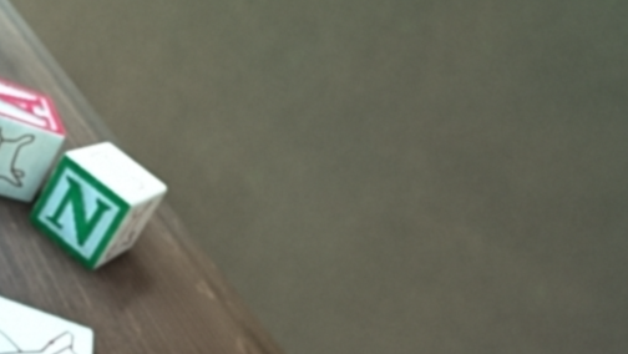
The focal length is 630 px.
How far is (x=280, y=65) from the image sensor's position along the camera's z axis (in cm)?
26.5

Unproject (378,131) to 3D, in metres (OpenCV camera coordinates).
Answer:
(0.022, -0.016, 0.236)

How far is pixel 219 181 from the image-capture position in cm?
27.4

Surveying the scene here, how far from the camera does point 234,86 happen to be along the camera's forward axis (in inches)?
10.91

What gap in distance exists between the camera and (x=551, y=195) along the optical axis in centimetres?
20.2

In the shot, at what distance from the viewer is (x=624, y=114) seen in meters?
0.195

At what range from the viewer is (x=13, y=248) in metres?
0.190

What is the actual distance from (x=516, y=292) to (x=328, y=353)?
0.069 m

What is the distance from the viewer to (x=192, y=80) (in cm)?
29.2

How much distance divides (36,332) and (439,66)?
159 millimetres

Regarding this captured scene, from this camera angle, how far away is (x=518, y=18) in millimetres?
215

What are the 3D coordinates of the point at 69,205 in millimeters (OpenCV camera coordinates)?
(-83, 9, 204)

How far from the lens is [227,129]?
276 mm

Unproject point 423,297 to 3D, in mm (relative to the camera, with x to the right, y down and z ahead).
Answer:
(35, 40, 217)

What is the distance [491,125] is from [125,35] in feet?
0.651
